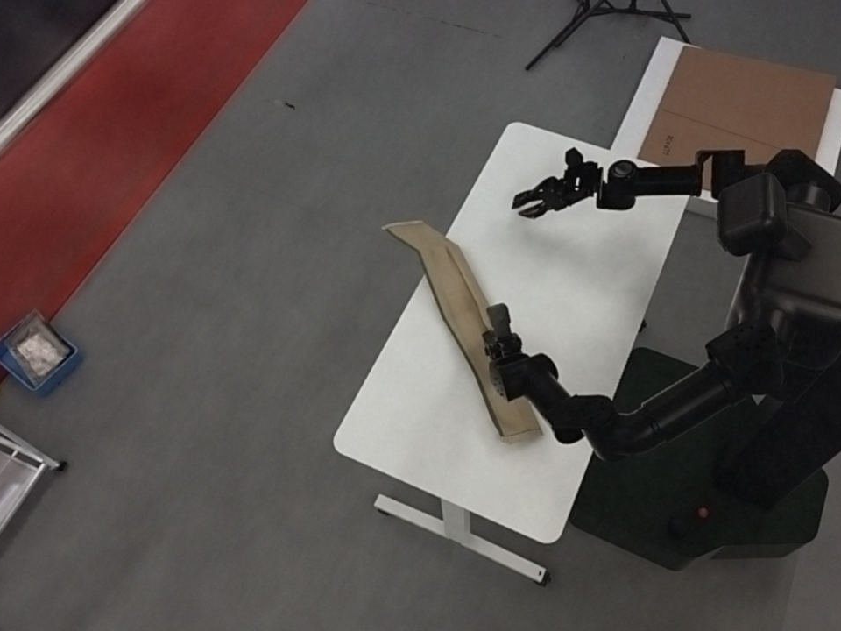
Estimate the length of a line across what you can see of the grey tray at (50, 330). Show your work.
Actual span: about 17.6 cm
Opposite edges: (18, 363), (55, 330)
Apparent span = sqrt((55 - 18)^2 + (363 - 330)^2) = 50 px
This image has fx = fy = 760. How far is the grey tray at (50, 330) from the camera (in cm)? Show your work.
Depth = focal length * actual span / apparent span = 760 * 17.6 / 50 = 267.5 cm
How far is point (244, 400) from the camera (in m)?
2.838
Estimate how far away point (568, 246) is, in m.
2.174
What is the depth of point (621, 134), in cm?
329.1
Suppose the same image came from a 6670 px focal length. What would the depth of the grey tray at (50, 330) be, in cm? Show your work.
Depth = focal length * actual span / apparent span = 6670 * 17.6 / 50 = 2347.8 cm
